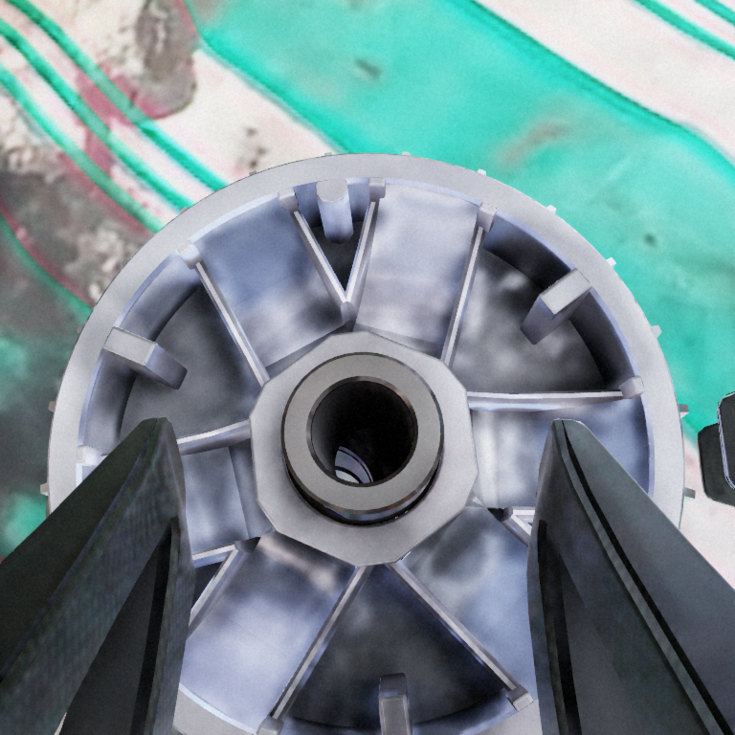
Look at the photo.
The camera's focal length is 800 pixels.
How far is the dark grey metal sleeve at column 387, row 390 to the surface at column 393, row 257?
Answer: 4.1 centimeters
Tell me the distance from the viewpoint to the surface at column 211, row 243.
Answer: 14.4 centimeters
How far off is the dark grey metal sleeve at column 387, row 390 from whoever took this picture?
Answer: 12.1 centimeters
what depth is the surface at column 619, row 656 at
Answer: 7.0 centimeters
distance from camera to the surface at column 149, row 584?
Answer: 9.5 centimeters
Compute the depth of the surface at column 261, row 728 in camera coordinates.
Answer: 12.2 centimeters
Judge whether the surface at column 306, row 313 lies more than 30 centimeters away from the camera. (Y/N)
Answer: N
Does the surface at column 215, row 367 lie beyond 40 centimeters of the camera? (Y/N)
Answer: N
